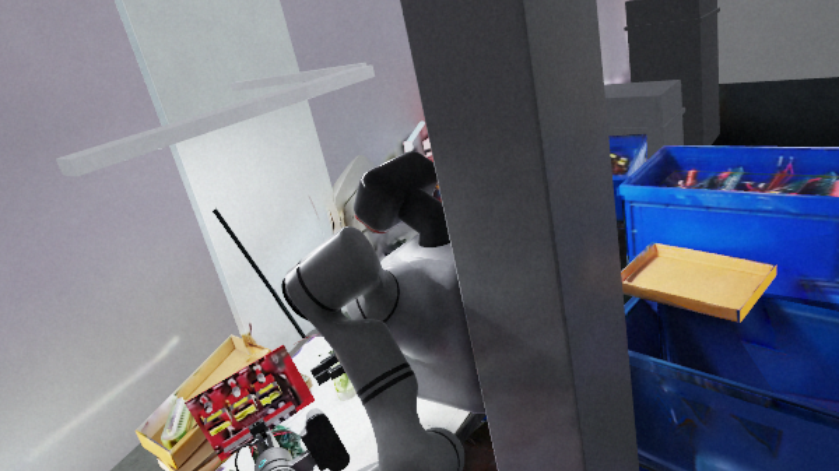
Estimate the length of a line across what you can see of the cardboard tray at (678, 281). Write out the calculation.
True size ~ 33.1 cm
Edge pixels: (623, 269), (761, 294)
Size in the image = sqrt((761 - 623)**2 + (294 - 269)**2) = 140 px
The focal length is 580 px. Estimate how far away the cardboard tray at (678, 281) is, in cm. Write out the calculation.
Depth = focal length * true size / size in the image = 580 * 33.1 / 140 = 137.1 cm
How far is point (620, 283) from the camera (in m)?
0.906
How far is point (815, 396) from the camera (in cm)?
132.6
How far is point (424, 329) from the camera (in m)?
0.821
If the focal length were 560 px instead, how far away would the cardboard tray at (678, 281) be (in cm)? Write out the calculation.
Depth = focal length * true size / size in the image = 560 * 33.1 / 140 = 132.4 cm
